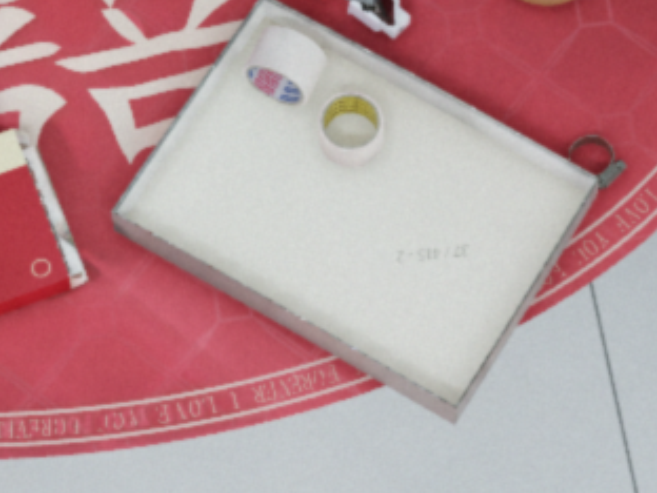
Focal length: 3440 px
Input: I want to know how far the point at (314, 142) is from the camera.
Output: 2.6 metres.
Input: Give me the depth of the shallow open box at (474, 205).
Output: 2.5 metres.
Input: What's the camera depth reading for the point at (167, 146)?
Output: 2.5 metres.
